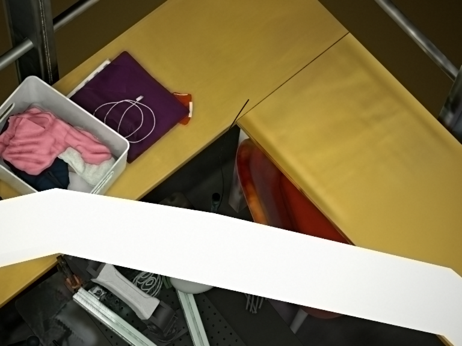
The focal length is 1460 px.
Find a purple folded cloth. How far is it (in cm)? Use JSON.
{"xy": [114, 81], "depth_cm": 454.9}
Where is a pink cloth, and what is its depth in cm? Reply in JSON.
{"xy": [22, 146], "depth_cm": 428.6}
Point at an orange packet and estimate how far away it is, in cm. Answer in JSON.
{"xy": [188, 104], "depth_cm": 454.0}
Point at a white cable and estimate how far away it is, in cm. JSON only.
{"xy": [140, 97], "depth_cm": 452.6}
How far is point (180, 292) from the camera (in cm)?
424.5
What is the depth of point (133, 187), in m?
4.429
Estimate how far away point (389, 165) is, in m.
4.506
